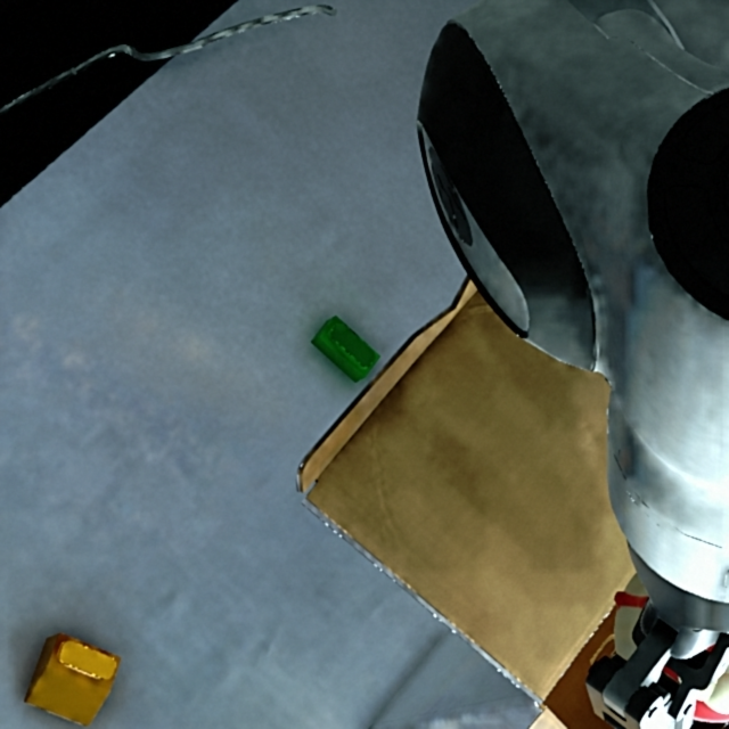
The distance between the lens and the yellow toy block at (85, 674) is 37.3 in.
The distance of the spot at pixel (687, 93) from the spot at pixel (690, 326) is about 2.5 in.
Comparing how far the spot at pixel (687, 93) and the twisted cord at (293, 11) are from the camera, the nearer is the spot at pixel (687, 93).
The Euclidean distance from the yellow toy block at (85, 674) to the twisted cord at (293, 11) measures 13.4 in.
